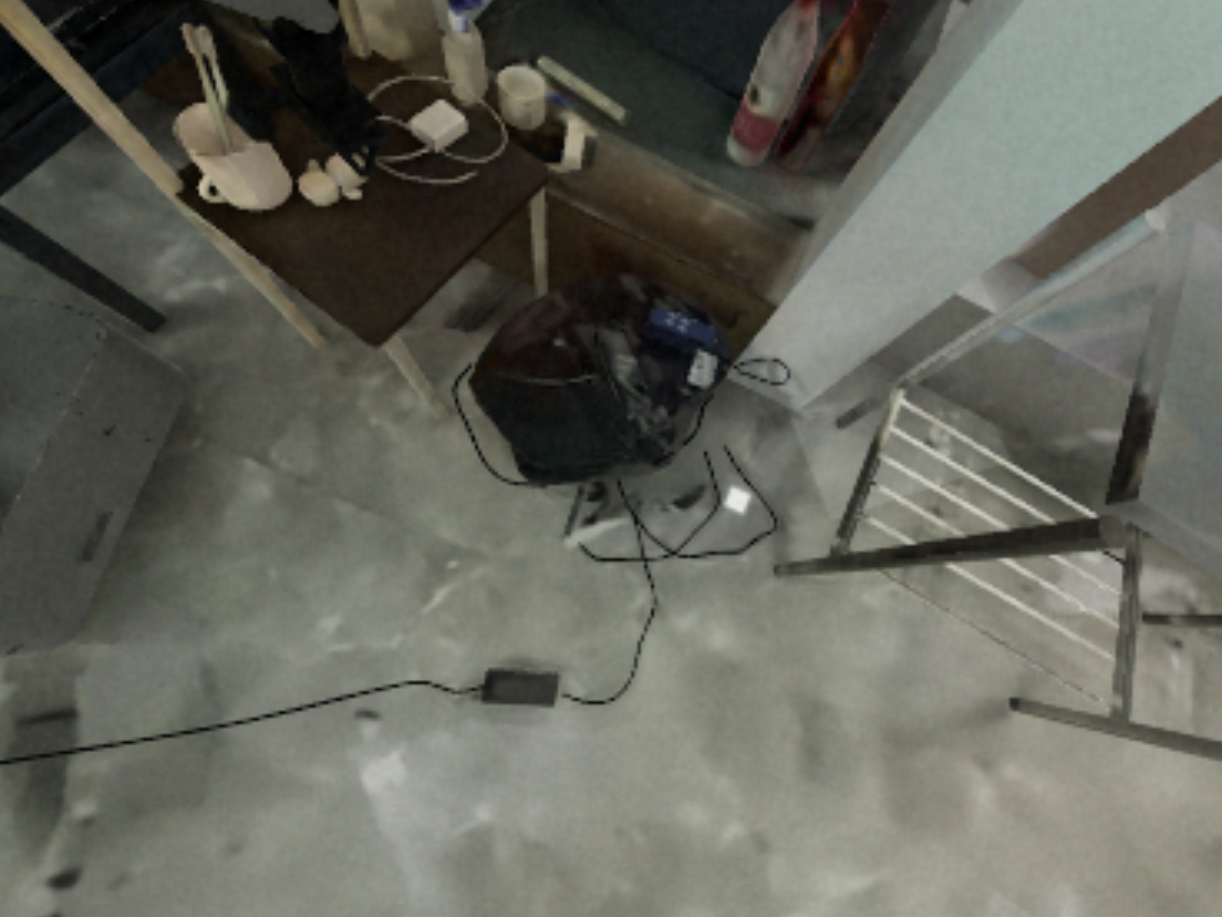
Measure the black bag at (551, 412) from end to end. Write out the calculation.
Actual size ≈ 25.8 cm
Endpoints: (504, 342), (586, 464)
Size in pixels = √((586 - 504)² + (464 - 342)²) = 147 px
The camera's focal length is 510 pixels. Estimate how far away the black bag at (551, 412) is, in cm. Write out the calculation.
Distance from the camera = focal length × actual size / size in pixels = 510 × 25.8 / 147 = 89.5 cm
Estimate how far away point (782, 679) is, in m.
1.085
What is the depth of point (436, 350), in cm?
111.8
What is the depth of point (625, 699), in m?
1.004
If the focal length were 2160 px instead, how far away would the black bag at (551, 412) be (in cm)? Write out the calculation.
Distance from the camera = focal length × actual size / size in pixels = 2160 × 25.8 / 147 = 379.1 cm
